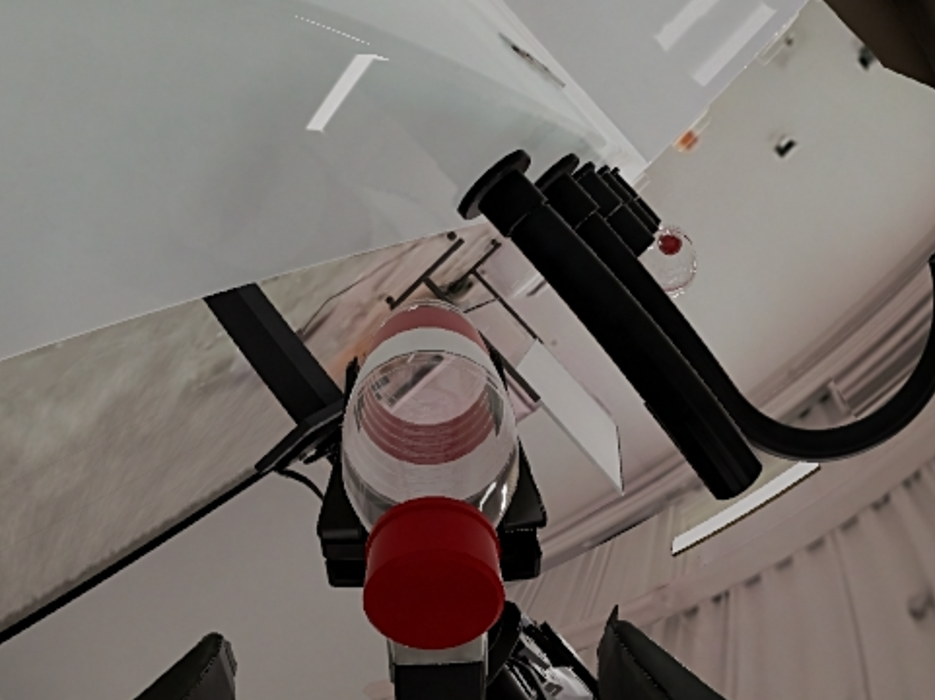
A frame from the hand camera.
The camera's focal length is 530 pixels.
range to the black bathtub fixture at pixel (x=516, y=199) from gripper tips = 19 centimeters
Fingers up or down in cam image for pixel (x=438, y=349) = Up
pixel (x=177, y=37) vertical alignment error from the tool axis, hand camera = Up 11 centimeters
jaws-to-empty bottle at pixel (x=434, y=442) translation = Right 0 centimeters, then up 2 centimeters, then forward 6 centimeters
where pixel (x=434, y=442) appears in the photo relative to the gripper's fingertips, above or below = Above
